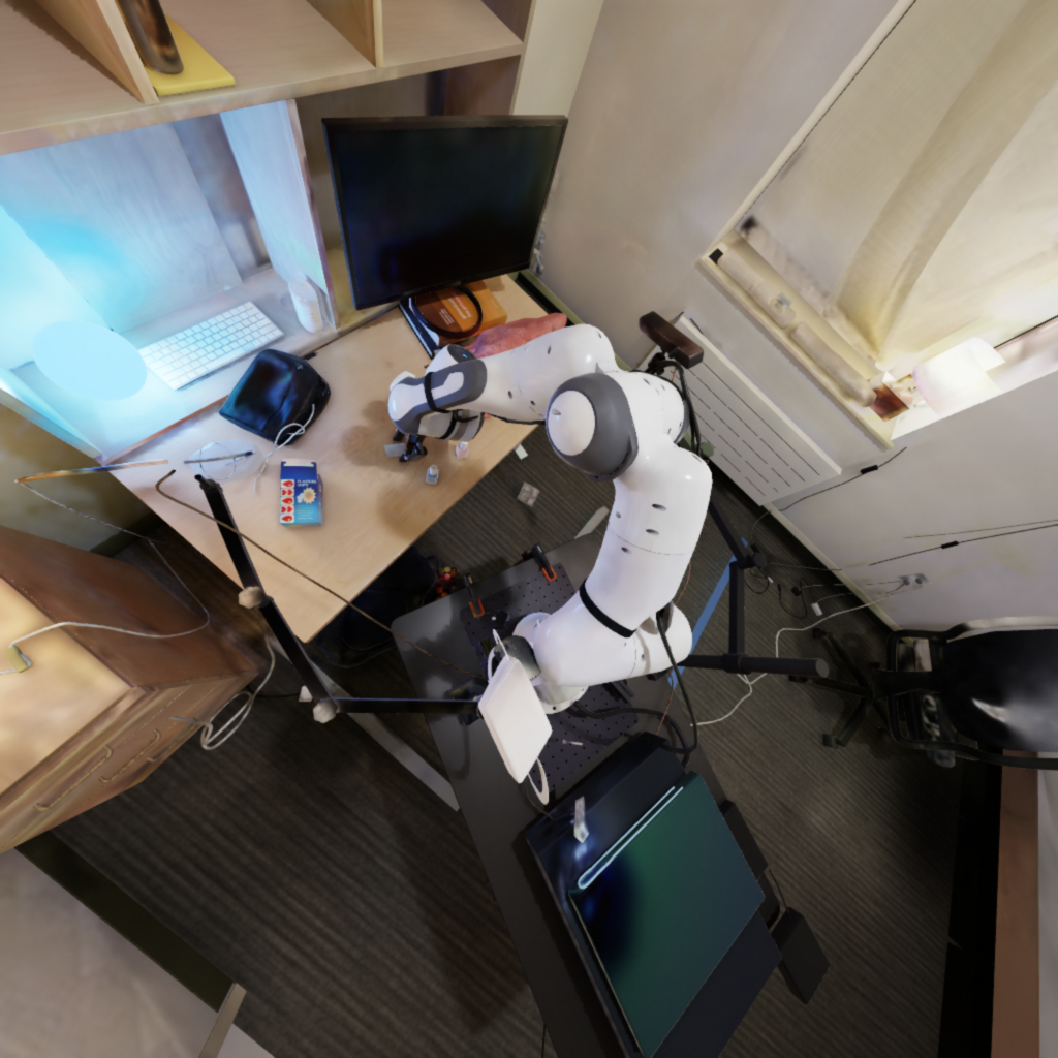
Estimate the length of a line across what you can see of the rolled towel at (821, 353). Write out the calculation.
True span ≈ 50.7 cm
Opposite edges: (794, 327), (873, 402)
Apparent span = sqrt((873 - 794)^2 + (402 - 327)^2) = 109 px
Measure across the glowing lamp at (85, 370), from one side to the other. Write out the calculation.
True span ≈ 13.9 cm
Opposite edges: (77, 395), (100, 326)
Apparent span = sqrt((100 - 77)^2 + (395 - 326)^2) = 73 px
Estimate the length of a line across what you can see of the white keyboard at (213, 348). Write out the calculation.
True span ≈ 12.2 cm
Opposite edges: (200, 322), (223, 366)
Apparent span = sqrt((223 - 200)^2 + (366 - 322)^2) = 50 px
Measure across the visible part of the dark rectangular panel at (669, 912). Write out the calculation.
True span ≈ 29.1 cm
Opposite edges: (608, 850), (718, 962)
Apparent span = sqrt((718 - 608)^2 + (962 - 850)^2) = 157 px
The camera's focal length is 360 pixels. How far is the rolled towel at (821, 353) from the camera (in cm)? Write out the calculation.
Depth = focal length * true span / apparent span = 360 * 50.7 / 109 = 167.4 cm
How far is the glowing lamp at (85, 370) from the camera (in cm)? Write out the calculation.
Depth = focal length * true span / apparent span = 360 * 13.9 / 73 = 68.5 cm
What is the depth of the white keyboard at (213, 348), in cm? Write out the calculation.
Depth = focal length * true span / apparent span = 360 * 12.2 / 50 = 87.8 cm
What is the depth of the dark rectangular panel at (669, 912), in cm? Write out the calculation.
Depth = focal length * true span / apparent span = 360 * 29.1 / 157 = 66.7 cm
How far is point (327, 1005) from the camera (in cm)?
112.8
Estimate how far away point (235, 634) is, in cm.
132.5
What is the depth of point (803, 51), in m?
1.15
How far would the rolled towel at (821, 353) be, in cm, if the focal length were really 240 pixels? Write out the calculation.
Depth = focal length * true span / apparent span = 240 * 50.7 / 109 = 111.6 cm
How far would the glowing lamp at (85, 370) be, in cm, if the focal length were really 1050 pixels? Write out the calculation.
Depth = focal length * true span / apparent span = 1050 * 13.9 / 73 = 199.9 cm
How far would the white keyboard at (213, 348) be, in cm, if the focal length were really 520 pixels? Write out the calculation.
Depth = focal length * true span / apparent span = 520 * 12.2 / 50 = 126.9 cm
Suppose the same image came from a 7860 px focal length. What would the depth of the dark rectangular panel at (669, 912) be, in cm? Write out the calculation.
Depth = focal length * true span / apparent span = 7860 * 29.1 / 157 = 1456.9 cm
